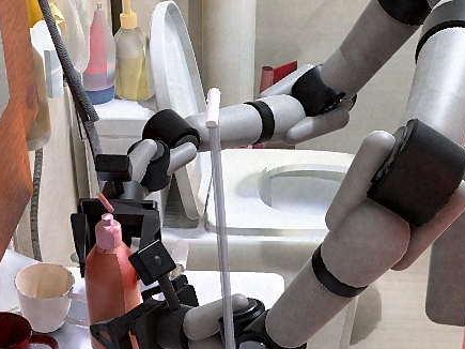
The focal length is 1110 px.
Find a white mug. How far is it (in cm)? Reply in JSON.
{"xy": [32, 284], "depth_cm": 164.0}
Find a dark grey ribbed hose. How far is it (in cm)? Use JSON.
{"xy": [64, 59], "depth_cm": 153.7}
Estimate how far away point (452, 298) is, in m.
1.519
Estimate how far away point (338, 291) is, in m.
1.110
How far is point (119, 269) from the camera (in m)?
1.352
